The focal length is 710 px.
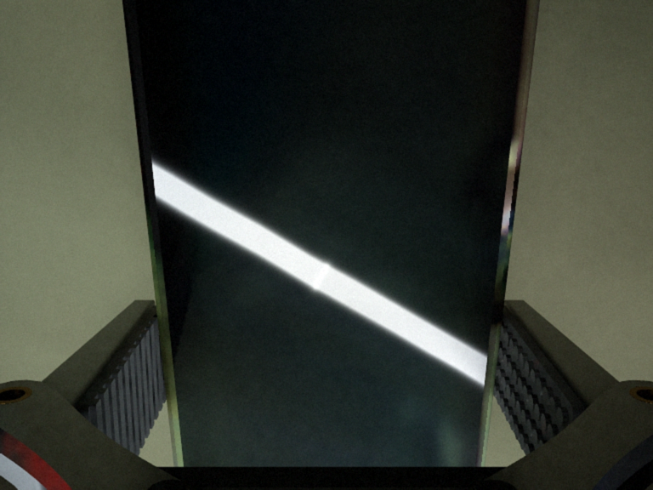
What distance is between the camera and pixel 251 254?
15.1cm

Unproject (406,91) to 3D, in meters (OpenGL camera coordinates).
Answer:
(0.015, 0.029, -0.136)

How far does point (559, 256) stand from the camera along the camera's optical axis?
0.225m

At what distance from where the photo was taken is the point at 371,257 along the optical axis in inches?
5.94

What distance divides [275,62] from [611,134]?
12.0 centimetres

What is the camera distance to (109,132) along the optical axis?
18.8 cm

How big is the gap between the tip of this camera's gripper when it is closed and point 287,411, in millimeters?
23

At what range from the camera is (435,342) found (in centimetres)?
15.9

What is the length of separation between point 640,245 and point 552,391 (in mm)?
121

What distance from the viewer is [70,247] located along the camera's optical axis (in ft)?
0.656

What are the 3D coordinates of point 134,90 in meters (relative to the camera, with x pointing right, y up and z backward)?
(-0.037, 0.030, -0.137)

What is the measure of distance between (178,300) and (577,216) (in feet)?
0.422

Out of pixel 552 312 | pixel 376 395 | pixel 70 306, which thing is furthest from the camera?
pixel 552 312

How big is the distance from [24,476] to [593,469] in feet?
0.258

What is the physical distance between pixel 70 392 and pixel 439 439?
90 mm

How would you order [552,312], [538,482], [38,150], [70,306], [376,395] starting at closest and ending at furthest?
[538,482] → [376,395] → [38,150] → [70,306] → [552,312]

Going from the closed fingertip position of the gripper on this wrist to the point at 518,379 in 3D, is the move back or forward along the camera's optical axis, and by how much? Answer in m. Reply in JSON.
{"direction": "back", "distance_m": 0.035}

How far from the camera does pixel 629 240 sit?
0.226 m

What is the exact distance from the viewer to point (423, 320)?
0.515 ft

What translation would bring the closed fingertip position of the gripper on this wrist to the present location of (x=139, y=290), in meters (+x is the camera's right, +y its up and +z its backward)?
(-0.055, 0.009, -0.029)

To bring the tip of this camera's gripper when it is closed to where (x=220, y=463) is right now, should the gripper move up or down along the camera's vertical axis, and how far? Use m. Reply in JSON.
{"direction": "down", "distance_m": 0.031}

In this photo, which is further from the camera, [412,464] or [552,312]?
[552,312]

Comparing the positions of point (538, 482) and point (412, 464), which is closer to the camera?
point (538, 482)

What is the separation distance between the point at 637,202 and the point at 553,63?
5.5 centimetres

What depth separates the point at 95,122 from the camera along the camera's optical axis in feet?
0.610

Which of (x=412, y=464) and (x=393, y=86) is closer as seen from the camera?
(x=393, y=86)

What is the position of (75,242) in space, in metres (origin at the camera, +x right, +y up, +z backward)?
(-0.070, 0.001, -0.199)
